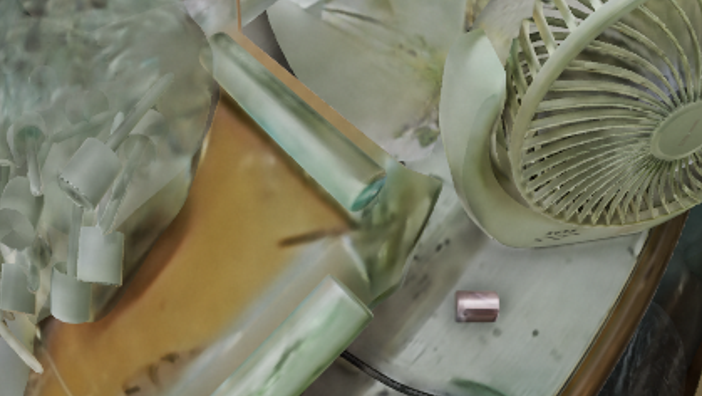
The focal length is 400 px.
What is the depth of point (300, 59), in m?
0.315
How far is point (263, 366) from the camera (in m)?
0.118
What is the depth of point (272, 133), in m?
0.165
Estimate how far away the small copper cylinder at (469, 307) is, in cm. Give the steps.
Real size ≈ 2.8 cm
Edge pixels: (452, 307), (499, 307)
Size in the image = 499 − 452 = 47 px
Depth = focal length × real size / size in the image = 400 × 2.8 / 47 = 23.8 cm
